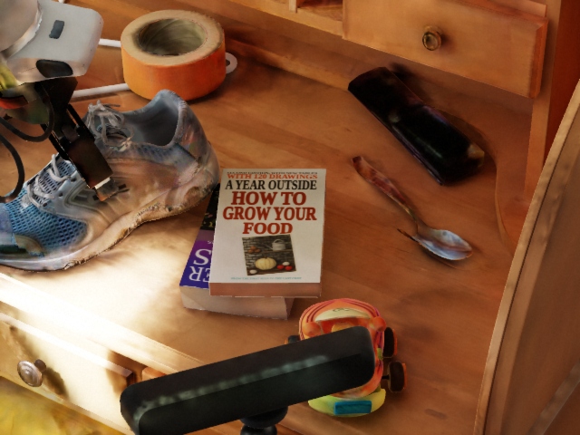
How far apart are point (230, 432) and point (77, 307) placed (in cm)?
19.5

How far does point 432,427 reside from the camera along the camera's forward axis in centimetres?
145.8

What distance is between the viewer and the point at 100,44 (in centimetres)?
194.5

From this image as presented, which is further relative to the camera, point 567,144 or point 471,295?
point 471,295

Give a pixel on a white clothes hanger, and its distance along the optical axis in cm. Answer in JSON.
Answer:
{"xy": [124, 87], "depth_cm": 186.7}

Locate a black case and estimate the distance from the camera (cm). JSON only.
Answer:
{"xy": [420, 129], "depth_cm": 175.7}

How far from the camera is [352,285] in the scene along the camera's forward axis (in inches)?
63.28

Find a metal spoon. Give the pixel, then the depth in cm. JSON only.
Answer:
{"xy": [439, 246], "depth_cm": 164.7}

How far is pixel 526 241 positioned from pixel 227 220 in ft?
1.264

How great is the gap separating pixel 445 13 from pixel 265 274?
30.3cm

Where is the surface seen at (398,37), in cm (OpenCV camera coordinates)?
(10.6, -17.7, 162.4)

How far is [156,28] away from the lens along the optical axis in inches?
74.42

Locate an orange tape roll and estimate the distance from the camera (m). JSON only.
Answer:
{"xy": [179, 33], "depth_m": 1.901}

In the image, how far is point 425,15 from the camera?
1.591 m

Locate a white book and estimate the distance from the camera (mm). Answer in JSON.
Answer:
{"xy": [256, 251], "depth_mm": 1574}

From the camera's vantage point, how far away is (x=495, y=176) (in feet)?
5.707

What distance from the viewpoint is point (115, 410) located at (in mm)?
1630

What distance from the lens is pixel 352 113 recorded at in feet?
6.008

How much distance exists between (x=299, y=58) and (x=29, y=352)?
476mm

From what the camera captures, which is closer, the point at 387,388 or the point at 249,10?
the point at 387,388

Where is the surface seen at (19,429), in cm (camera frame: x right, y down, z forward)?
(-28.7, 22.5, 175.7)

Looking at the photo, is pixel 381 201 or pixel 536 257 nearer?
pixel 536 257
